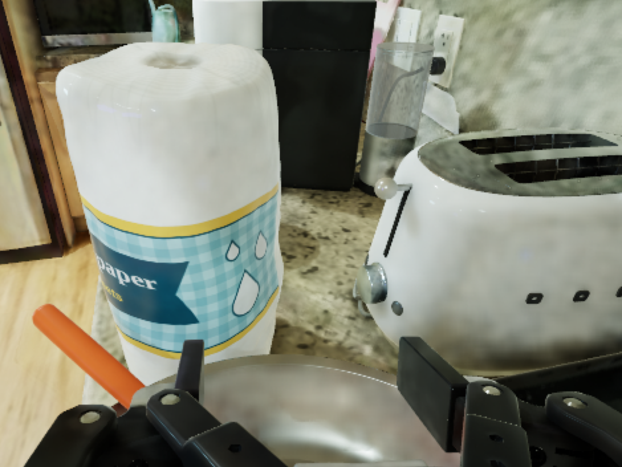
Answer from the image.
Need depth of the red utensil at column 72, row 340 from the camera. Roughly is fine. about 26 centimeters
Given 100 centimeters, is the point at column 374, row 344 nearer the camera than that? yes
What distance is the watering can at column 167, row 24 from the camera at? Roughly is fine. about 168 centimeters
